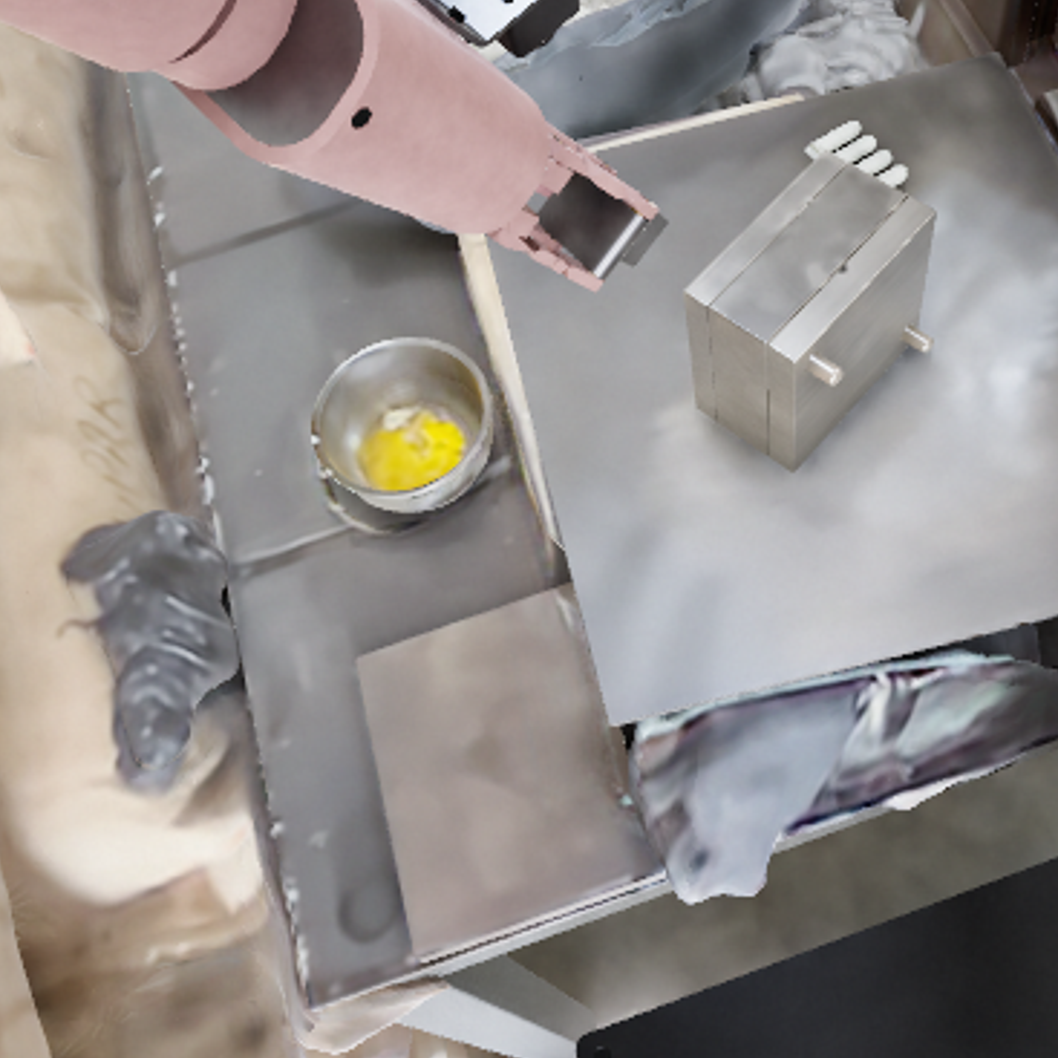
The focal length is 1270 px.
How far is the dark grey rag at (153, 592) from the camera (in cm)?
66.8
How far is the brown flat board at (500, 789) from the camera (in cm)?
64.5
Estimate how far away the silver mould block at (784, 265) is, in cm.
56.7
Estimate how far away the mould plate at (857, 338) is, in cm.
55.0
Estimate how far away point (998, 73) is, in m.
0.692
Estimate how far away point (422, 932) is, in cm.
59.6
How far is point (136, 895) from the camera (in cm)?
67.7
